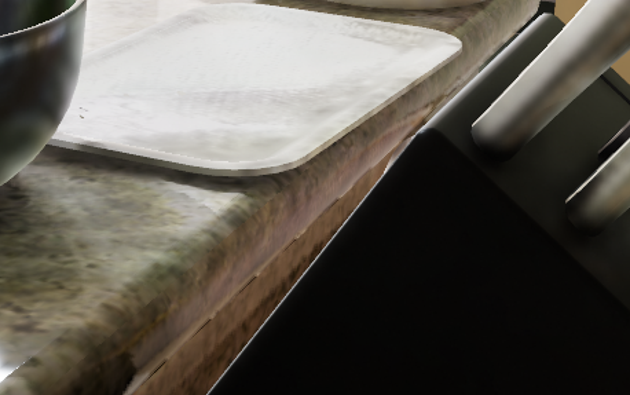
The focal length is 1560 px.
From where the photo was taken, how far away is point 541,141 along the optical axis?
39.0 centimetres

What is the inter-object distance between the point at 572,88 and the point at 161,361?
0.746 feet

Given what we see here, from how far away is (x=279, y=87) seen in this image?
0.738 m

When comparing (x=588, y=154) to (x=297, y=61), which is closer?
(x=588, y=154)

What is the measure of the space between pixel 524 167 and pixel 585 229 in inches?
0.82

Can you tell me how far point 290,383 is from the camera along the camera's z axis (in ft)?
1.276

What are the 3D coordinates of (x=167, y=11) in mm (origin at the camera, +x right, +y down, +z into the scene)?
(-83, -105, 882)

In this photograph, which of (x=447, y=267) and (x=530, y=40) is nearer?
(x=447, y=267)

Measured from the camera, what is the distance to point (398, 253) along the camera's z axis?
1.203 feet

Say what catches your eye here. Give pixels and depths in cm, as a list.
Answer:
- white tray (238, 117): 69.2 cm

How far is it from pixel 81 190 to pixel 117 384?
0.129 metres

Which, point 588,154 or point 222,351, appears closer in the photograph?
point 588,154

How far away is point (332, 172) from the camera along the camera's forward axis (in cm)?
67.6

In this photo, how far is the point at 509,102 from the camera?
0.358 m

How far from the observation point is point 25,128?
1.806 ft

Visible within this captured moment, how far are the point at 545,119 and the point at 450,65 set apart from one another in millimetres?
486

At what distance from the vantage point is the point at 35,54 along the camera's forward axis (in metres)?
0.540

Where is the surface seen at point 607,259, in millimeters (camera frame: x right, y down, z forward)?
(68, 14, 365)
